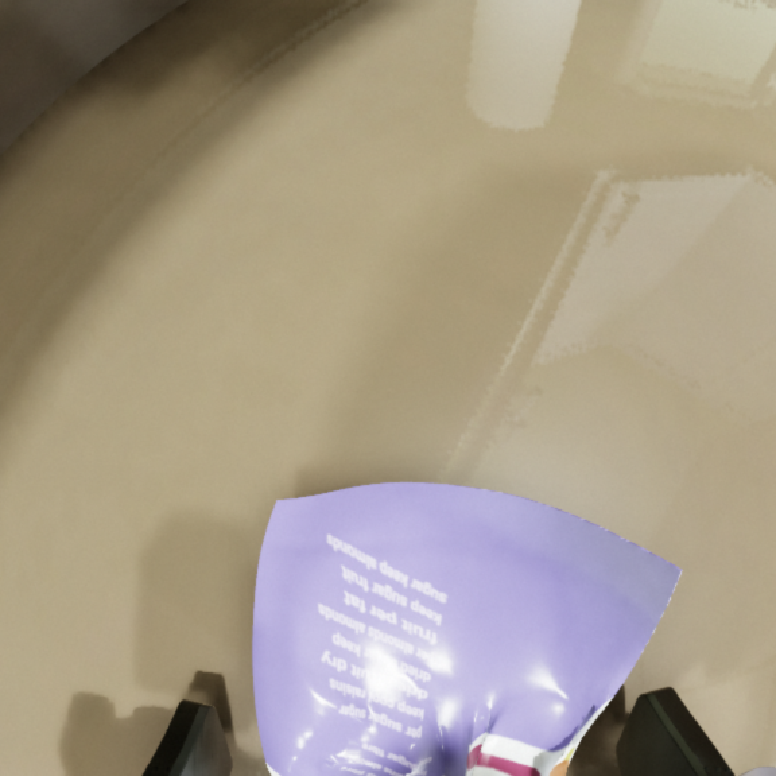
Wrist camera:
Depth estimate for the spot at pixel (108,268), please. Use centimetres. 12.2 centimetres
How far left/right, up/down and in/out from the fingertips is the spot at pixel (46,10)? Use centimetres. left: 18.8 centimetres, up: 25.7 centimetres, forward: 7.5 centimetres
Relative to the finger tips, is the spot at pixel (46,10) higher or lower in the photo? higher
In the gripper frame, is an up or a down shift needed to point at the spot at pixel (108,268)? up
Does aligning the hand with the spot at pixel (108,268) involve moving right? no
